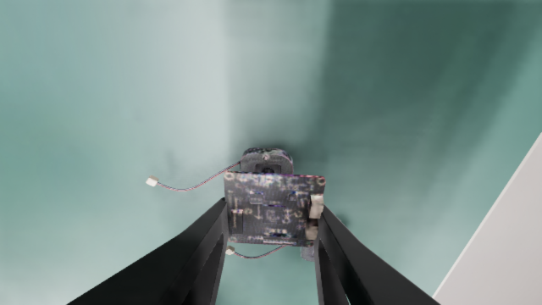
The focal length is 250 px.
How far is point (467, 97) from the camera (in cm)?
11.5
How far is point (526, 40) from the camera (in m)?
0.102
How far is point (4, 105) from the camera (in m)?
0.124
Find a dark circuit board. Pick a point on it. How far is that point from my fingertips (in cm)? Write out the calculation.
Where the fingertips would meet: at (272, 211), depth ~ 11.0 cm
Dark circuit board: at (295, 224), depth ~ 10.6 cm
Forward = object depth - fingertip depth = 10.6 - 11.0 = -0.4 cm
Right of the fingertips ~ 0.9 cm
Down from the fingertips ~ 0.4 cm
Distance = sqrt(forward**2 + right**2 + down**2) = sqrt((-0.4)**2 + 0.9**2 + 0.4**2) = 1.1 cm
